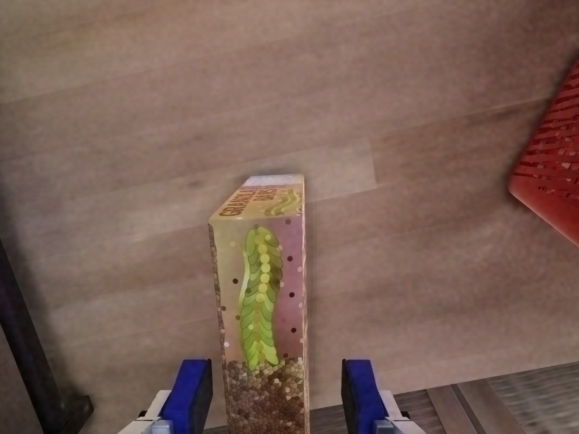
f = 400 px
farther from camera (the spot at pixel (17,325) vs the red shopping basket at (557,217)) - The spot at pixel (17,325)
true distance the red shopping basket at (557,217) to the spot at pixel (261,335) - 14.5 cm
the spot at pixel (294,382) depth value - 16.1 cm
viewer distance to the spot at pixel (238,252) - 14.7 cm
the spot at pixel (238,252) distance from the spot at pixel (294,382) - 6.0 cm
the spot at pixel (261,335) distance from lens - 15.4 cm
